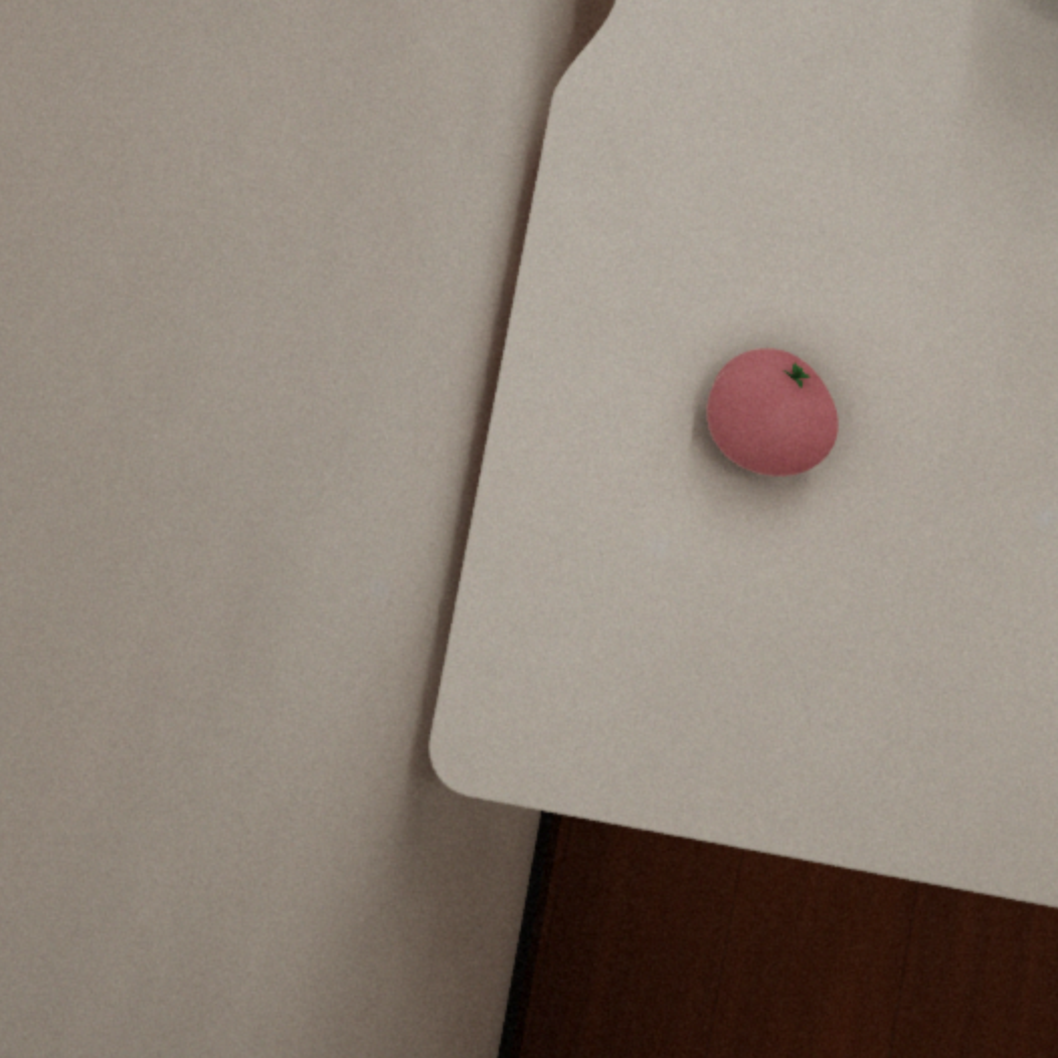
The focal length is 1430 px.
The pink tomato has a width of 7.1cm.
